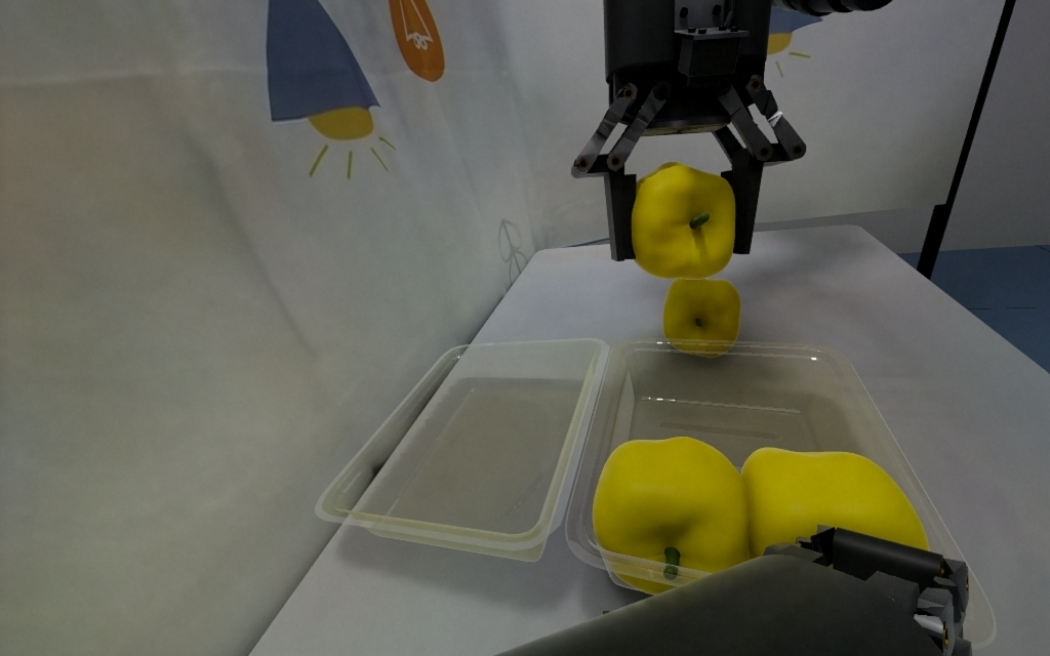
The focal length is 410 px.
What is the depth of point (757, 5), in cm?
23.2
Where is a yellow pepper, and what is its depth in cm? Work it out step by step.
Pixel: (689, 203)
Opposite edges: (683, 164), (683, 278)
Size in pixels = 278 - 164 = 114 px
Actual size: about 7.2 cm
Depth = focal length * actual size / size in pixels = 410 * 7.2 / 114 = 25.9 cm
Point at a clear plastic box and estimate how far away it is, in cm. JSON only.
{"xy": [441, 454], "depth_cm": 34.8}
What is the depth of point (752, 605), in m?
0.063
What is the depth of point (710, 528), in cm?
18.9
